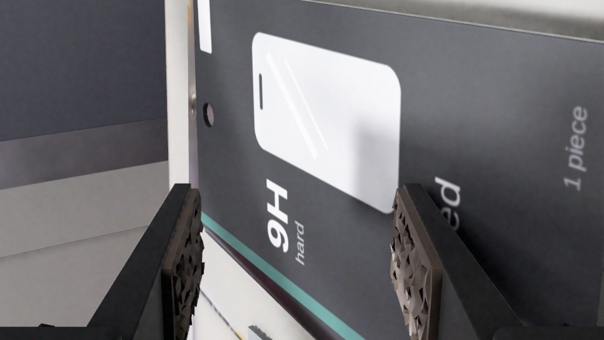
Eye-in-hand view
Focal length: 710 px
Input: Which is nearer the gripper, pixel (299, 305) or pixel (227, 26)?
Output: Pixel (299, 305) is the closer one.
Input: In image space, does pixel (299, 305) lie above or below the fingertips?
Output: In the image, pixel (299, 305) is below the fingertips.
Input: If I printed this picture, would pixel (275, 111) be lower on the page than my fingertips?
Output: No.
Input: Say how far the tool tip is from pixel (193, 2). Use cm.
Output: Something like 13.3 cm.
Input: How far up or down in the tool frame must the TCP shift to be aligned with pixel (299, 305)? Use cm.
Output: Move the gripper 5.2 cm down.
